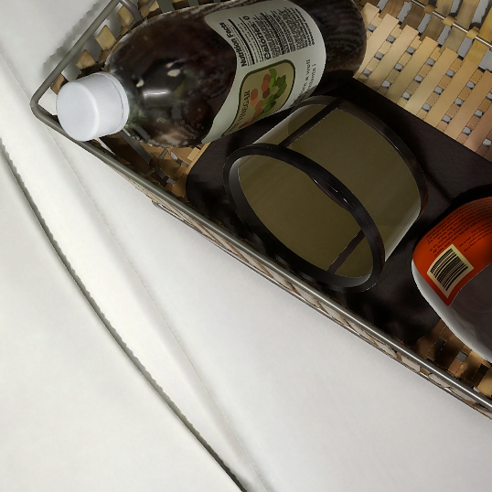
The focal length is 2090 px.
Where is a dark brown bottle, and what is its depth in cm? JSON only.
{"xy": [197, 102], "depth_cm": 101.4}
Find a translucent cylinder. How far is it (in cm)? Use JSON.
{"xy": [328, 185], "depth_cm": 98.8}
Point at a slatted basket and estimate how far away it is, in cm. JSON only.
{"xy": [467, 376], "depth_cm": 106.4}
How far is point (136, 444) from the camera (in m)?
1.087
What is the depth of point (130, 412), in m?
1.091
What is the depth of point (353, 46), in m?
1.090
